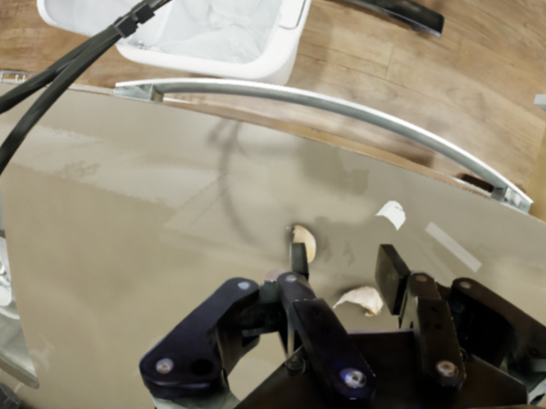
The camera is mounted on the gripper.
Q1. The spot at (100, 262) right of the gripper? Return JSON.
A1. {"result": false}

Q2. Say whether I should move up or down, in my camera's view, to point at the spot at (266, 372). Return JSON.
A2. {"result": "down"}

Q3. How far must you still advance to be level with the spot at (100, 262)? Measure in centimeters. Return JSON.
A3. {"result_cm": 8.9}

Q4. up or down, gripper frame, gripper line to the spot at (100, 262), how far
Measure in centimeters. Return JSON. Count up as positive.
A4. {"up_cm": -5.4}

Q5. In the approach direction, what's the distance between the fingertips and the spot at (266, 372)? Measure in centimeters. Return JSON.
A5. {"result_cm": 8.2}

